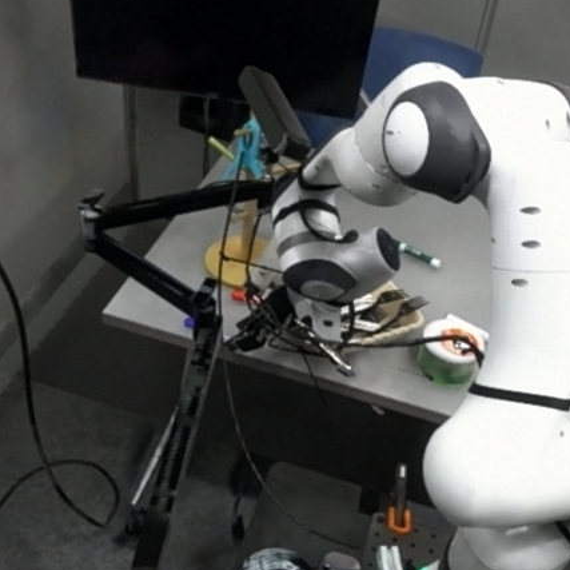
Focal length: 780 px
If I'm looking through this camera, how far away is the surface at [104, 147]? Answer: 2.54 m.
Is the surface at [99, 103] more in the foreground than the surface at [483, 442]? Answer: Nope
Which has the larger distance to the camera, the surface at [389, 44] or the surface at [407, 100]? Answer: The surface at [389, 44] is more distant.
